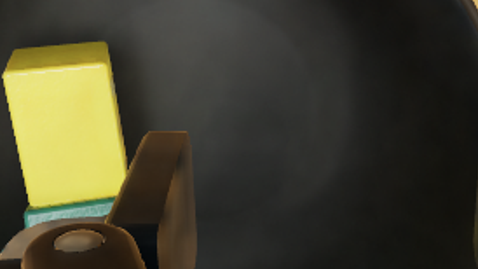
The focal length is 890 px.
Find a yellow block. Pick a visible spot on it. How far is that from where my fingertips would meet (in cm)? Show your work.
Where the fingertips would meet: pixel (338, 184), depth ≈ 14.2 cm
Yellow block: pixel (49, 96), depth ≈ 24.3 cm
Forward = object depth - fingertip depth = 24.3 - 14.2 = 10.1 cm
Right of the fingertips ≈ -7.3 cm
Down from the fingertips ≈ -1.8 cm
Distance = √(forward² + right² + down²) = √(10.1² + (-7.3)² + (-1.8)²) = 12.6 cm
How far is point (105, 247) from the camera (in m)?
0.091
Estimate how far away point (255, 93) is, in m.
0.276
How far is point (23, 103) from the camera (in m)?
0.242
